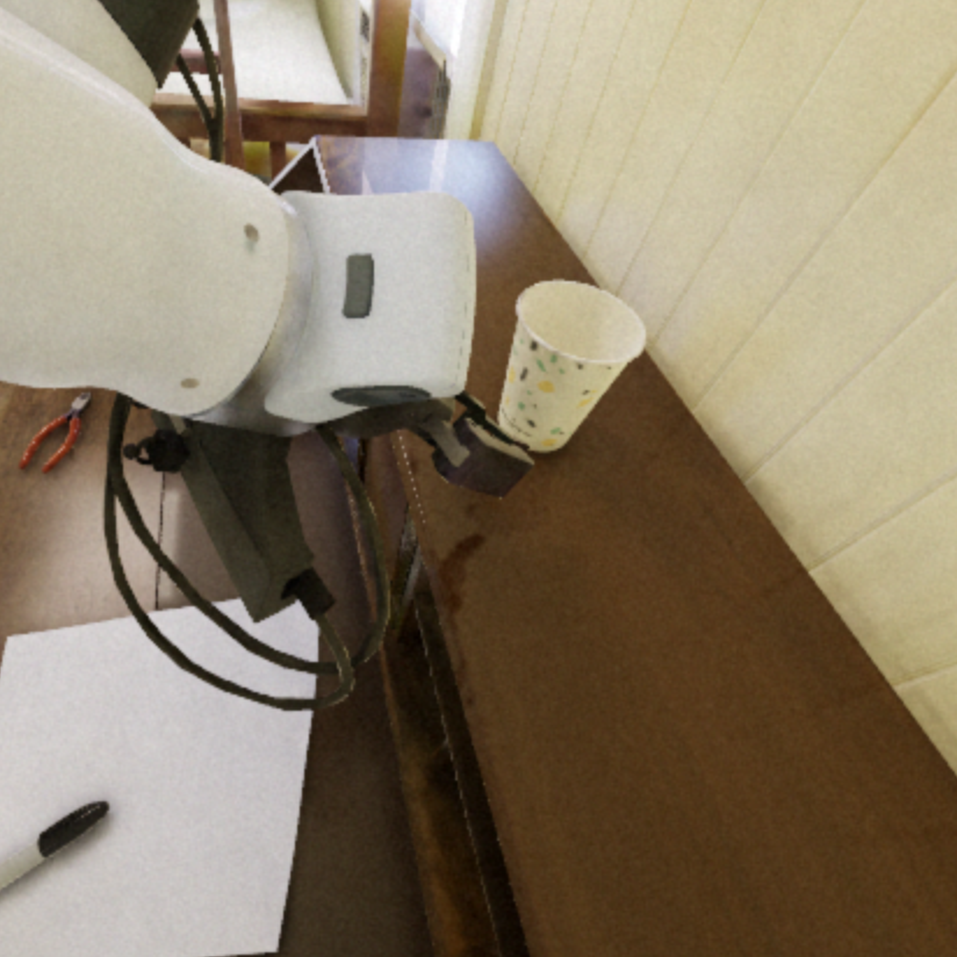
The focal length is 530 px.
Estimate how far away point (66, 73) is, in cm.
11.8
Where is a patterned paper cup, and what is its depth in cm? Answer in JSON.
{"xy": [556, 375], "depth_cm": 35.0}
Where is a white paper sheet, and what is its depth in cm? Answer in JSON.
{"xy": [210, 816], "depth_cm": 45.6}
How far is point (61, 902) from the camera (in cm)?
41.3
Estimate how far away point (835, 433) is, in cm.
37.9
